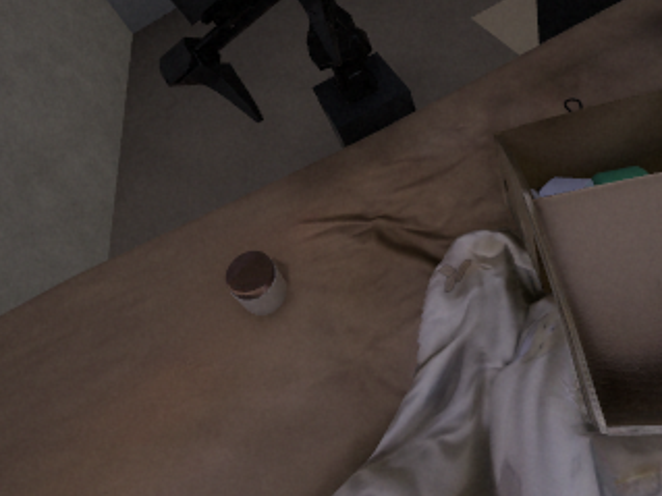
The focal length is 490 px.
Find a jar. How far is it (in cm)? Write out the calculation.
Position in the image: (270, 306)
Edges: (246, 309), (283, 278)
Size in pixels = sqrt((283 - 246)^2 + (309 - 278)^2) = 48 px
True size: about 6.3 cm
Depth = focal length * true size / size in pixels = 490 * 6.3 / 48 = 64.3 cm
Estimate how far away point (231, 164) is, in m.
1.620
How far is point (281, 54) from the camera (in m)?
1.895
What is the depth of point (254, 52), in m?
1.989
